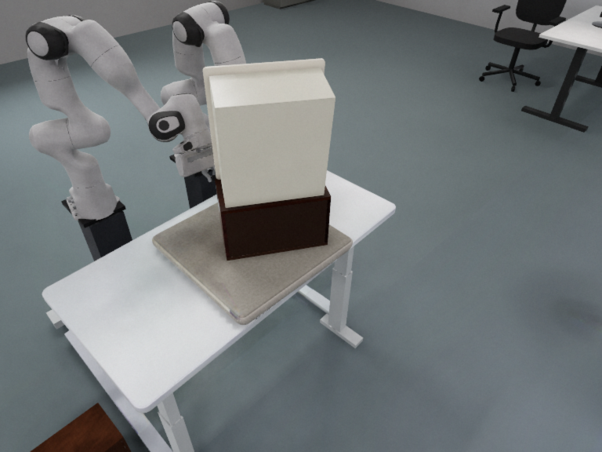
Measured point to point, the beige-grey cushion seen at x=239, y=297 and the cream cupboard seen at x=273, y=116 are 0.56 m apart.
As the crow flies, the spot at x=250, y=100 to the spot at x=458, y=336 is 1.80 m.
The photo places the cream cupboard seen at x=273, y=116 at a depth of 1.16 m.
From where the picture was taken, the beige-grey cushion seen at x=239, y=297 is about 1.37 m away.
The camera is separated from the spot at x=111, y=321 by 1.37 m.
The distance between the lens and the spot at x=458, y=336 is 2.36 m.
